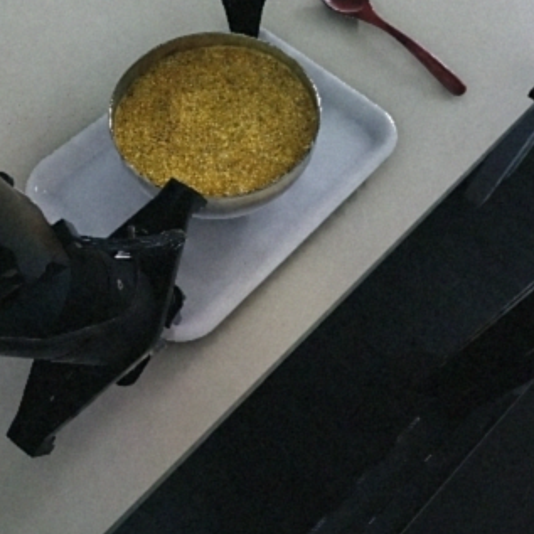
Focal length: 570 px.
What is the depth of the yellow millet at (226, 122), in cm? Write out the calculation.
True size ~ 14.3 cm
Endpoints: (116, 122), (315, 122)
Size in the image = 315 - 116 = 199 px
Depth = focal length * true size / size in the image = 570 * 14.3 / 199 = 41.0 cm
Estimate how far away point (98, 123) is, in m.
0.473
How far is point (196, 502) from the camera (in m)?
1.016
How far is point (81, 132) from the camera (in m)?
0.469
